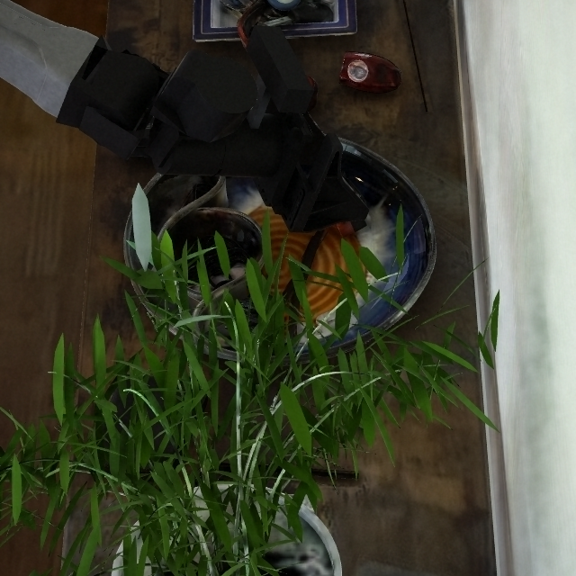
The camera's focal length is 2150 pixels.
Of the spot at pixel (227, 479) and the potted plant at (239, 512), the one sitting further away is the spot at pixel (227, 479).
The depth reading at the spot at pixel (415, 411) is one hundred eighty-seven centimetres.
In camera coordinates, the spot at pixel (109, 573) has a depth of one hundred seventy-seven centimetres.
